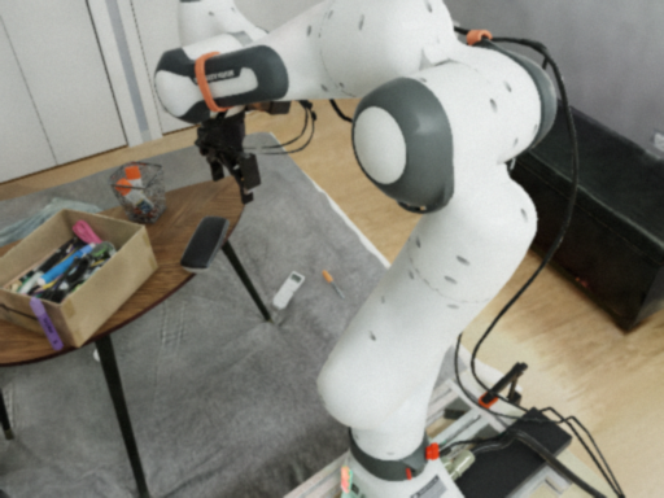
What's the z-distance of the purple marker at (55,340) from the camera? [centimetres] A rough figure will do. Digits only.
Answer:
107
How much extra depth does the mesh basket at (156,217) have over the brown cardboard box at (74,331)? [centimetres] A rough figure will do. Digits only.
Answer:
30
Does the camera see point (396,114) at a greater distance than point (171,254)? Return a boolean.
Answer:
false
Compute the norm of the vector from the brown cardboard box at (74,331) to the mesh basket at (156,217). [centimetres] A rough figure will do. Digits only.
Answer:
37
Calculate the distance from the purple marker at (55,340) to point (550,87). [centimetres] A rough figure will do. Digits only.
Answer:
90
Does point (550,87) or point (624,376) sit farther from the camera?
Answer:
point (624,376)
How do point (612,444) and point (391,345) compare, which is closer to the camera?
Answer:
point (391,345)
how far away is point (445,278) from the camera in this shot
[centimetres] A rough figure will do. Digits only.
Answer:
60
